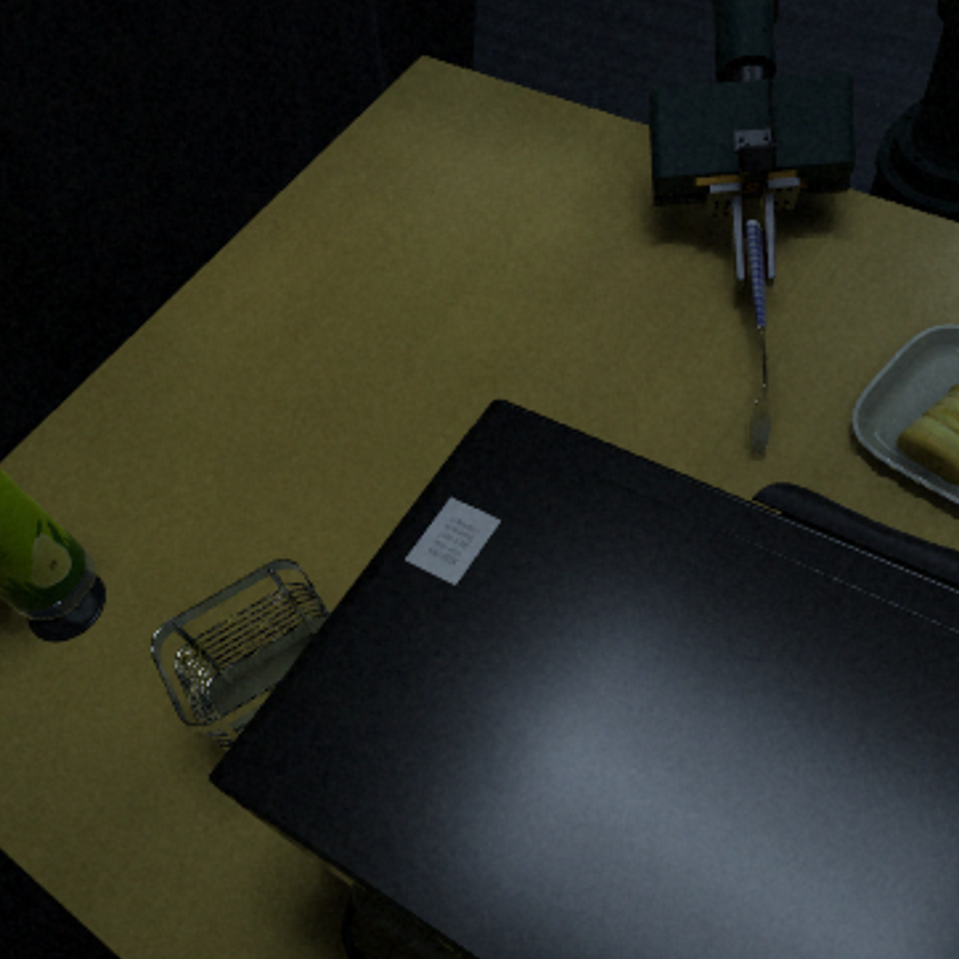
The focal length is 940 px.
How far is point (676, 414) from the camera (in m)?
0.708
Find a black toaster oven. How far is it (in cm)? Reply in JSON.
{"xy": [674, 692], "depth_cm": 39.3}
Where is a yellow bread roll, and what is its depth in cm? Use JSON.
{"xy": [952, 425], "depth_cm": 63.3}
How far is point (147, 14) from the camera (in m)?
1.165
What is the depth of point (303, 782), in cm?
39.6
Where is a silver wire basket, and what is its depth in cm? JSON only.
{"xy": [274, 658], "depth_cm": 64.0}
